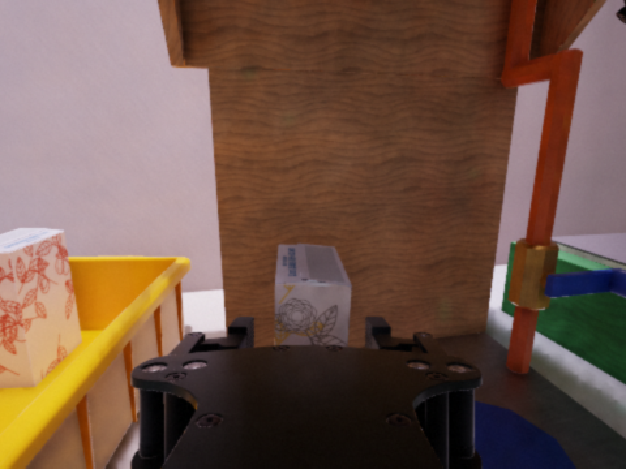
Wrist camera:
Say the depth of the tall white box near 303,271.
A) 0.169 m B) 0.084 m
A
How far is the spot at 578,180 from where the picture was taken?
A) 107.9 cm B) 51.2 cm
B
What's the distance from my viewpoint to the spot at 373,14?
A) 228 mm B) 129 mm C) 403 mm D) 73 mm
A
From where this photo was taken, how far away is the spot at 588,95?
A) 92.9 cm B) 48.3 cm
B
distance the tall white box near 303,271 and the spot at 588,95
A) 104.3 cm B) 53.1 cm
B
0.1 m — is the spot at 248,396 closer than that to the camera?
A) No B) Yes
B
